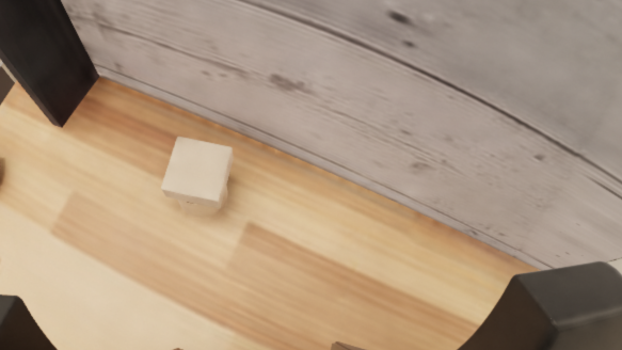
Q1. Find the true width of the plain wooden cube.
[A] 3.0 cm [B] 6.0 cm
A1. [A] 3.0 cm

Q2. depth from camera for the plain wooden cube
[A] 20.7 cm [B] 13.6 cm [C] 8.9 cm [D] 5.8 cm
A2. [A] 20.7 cm

